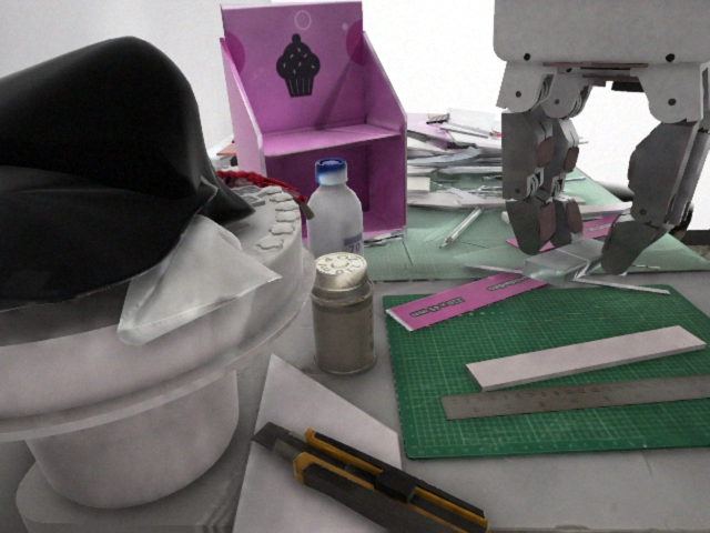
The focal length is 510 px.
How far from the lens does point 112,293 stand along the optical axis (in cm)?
22.8

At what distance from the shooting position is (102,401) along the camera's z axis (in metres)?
0.22

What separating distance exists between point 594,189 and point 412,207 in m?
0.31

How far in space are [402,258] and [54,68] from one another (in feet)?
1.46

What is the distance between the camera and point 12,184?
0.20 meters

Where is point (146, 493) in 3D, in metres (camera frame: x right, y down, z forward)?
(-0.127, 0.139, 0.313)

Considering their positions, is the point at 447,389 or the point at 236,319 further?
the point at 447,389

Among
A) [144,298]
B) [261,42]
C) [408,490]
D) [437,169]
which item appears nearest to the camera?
[144,298]

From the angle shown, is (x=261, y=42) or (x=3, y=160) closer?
(x=3, y=160)

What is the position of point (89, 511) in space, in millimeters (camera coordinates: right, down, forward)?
(-165, 152, 317)

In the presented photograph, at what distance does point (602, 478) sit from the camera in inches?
12.88

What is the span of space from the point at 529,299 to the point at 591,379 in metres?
0.13

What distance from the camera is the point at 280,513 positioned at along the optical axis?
0.31 metres

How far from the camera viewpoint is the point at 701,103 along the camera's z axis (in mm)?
336

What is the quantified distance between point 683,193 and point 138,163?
1.356ft

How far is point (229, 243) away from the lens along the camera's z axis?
0.24m

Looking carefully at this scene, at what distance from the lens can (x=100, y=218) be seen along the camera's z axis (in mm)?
204
